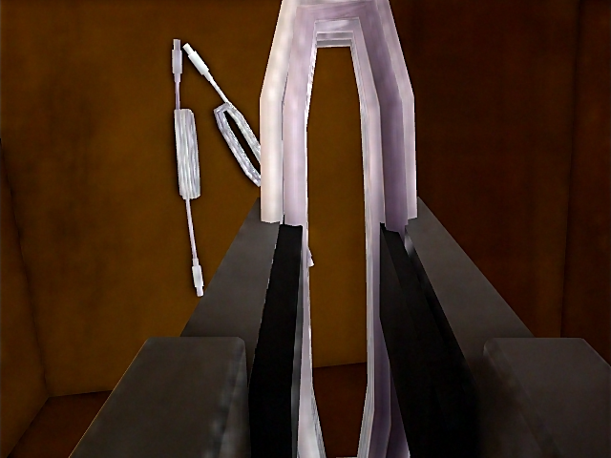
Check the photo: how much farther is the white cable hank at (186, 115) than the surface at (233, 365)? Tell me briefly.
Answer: It's 0.398 m farther away.
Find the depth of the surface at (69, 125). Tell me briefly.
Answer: Close to 0.438 m.
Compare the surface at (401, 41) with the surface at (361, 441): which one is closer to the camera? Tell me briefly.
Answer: The closer one is the surface at (361, 441).
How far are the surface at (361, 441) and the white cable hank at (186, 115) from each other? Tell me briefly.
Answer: Close to 0.384 m.
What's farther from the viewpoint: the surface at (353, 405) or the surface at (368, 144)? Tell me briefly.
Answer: The surface at (353, 405) is further away.
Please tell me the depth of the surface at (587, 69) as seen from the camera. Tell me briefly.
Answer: 0.461 m from the camera.
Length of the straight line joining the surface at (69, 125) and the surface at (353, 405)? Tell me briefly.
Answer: Estimated: 0.325 m.
